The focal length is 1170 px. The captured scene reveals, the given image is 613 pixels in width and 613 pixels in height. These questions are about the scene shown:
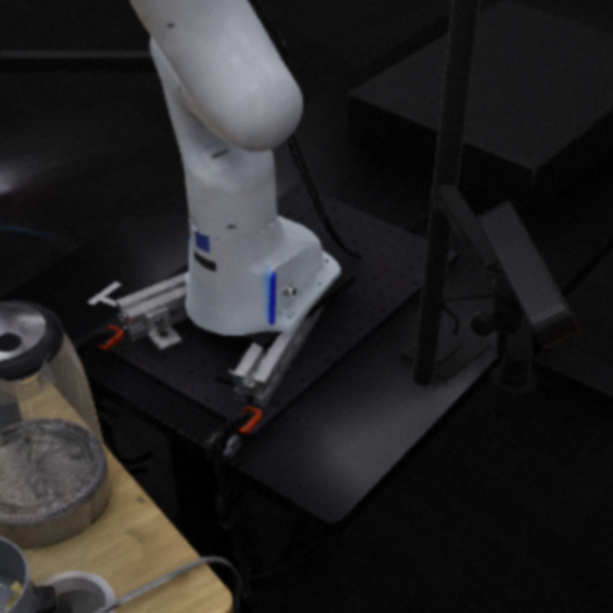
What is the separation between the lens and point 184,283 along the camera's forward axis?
63.30 inches

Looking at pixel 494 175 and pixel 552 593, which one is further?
pixel 552 593

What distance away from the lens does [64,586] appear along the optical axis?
3.888 feet

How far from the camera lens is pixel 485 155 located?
178.6cm

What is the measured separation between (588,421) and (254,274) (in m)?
1.243

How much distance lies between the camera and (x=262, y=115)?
4.119 ft

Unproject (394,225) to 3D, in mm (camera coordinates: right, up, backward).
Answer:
(132, 121, -1758)

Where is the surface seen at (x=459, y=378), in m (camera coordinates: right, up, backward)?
(0.200, -0.094, -1.525)

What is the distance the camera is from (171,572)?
1168mm

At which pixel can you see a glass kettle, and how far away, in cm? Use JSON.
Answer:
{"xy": [46, 467], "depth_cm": 115.5}

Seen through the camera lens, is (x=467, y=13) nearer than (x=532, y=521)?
Yes

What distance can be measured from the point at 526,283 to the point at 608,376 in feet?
5.128

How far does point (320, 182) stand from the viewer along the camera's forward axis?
6.164ft

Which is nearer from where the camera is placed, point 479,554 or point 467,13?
point 467,13

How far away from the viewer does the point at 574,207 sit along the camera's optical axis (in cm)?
181.2

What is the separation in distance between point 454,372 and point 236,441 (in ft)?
0.984

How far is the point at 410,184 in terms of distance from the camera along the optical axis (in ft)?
6.134

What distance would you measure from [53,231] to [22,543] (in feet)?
6.544
